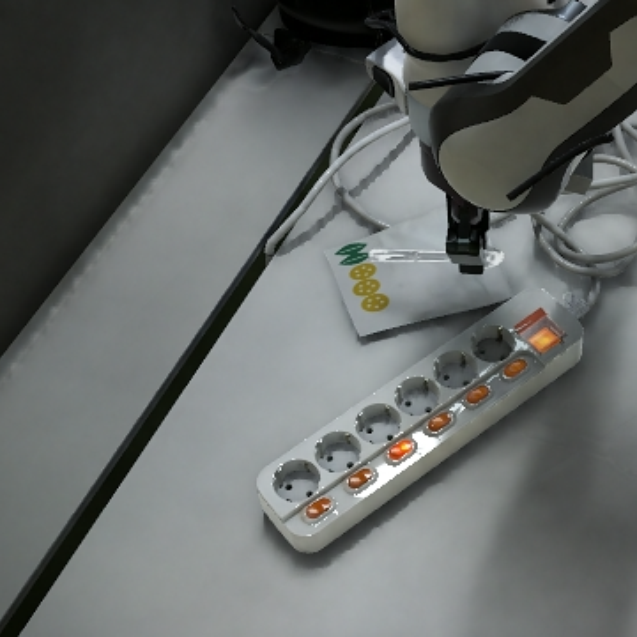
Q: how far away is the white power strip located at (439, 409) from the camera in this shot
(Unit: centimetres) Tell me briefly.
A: That's 107.4 cm.
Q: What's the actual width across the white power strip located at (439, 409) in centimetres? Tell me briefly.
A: Maybe 8.0 cm.
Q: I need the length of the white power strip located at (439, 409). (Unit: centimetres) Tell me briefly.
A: Roughly 34.2 cm at its longest.
